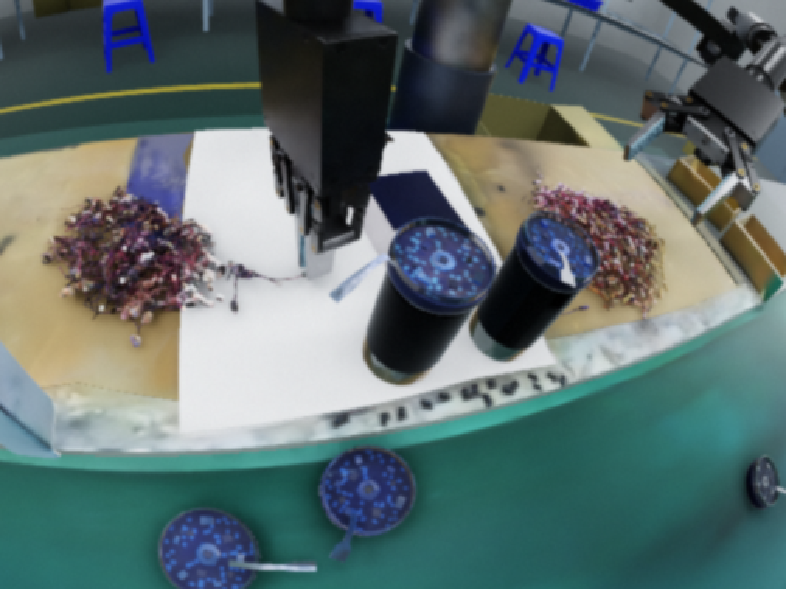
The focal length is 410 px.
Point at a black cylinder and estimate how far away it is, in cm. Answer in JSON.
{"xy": [415, 348], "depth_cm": 25.3}
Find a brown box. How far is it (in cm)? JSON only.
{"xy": [755, 255], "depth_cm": 43.5}
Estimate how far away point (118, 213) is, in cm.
37.2
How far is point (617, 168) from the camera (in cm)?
61.0
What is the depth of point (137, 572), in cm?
19.1
